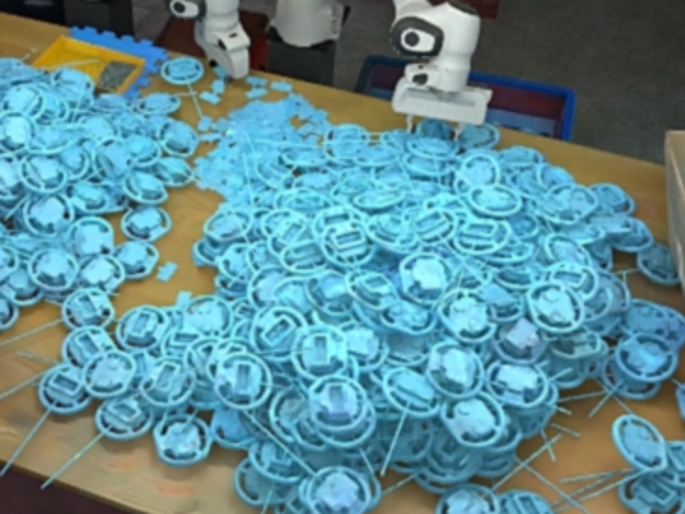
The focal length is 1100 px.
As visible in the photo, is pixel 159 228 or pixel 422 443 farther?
pixel 159 228

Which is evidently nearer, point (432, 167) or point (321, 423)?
point (321, 423)

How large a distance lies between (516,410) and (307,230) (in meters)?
0.529

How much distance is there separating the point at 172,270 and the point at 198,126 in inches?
18.41

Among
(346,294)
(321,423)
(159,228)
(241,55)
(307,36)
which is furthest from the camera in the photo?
(307,36)

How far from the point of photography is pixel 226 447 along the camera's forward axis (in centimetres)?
194.0

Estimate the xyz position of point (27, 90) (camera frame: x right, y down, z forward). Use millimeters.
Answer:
(-701, -370, 2369)

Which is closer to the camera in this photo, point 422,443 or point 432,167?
point 422,443

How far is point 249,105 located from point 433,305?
34.83 inches

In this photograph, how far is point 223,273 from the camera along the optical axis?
2.165 metres

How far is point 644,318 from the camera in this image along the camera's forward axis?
2.196 meters

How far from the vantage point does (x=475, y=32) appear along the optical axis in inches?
91.19

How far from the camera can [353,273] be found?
202.4 centimetres

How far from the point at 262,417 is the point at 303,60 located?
120.0 centimetres

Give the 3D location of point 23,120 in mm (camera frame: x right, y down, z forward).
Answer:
(-683, -292, 2284)

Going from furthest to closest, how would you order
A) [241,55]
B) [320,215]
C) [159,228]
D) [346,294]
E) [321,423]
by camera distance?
[241,55] > [159,228] > [320,215] > [346,294] > [321,423]

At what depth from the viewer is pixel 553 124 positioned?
11.109 ft

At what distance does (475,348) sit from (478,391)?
93 millimetres

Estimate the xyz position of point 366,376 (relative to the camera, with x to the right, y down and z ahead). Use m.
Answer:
(0.041, 0.212, 1.987)

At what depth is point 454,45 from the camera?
2.315 m

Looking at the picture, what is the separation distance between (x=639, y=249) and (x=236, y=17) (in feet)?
3.433

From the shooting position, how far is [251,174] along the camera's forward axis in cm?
243.4

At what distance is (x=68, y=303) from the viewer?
2.147 meters
